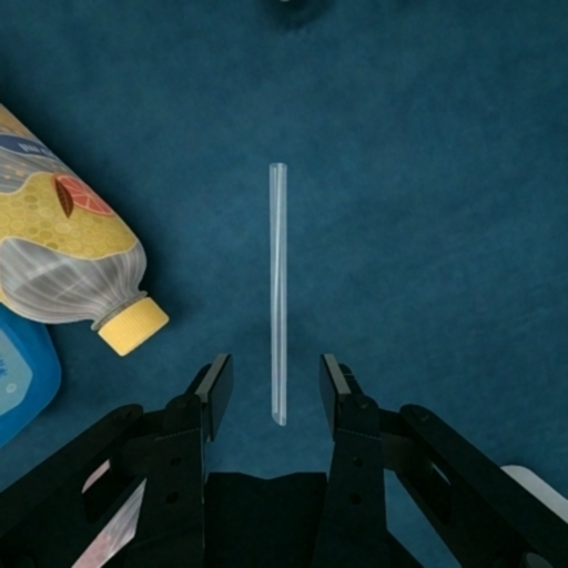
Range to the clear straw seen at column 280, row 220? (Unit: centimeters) 15.1
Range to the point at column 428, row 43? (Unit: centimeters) 14.3
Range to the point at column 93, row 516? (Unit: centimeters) 6.9
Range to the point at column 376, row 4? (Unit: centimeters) 14.0
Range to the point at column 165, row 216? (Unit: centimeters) 16.0
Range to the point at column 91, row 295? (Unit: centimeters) 11.6
